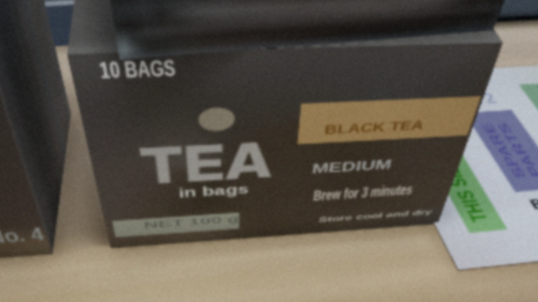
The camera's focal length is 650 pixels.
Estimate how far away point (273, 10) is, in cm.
20.0
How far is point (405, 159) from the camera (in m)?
0.26
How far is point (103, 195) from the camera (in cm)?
24.6
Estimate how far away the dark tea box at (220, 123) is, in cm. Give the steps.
Actual span ≈ 14.8 cm
Opposite edges: (77, 98), (459, 165)
Span in the image = sqrt((459 - 77)^2 + (165 - 98)^2) = 388 px
Depth = focal length * actual span / span in the image = 650 * 14.8 / 388 = 24.8 cm
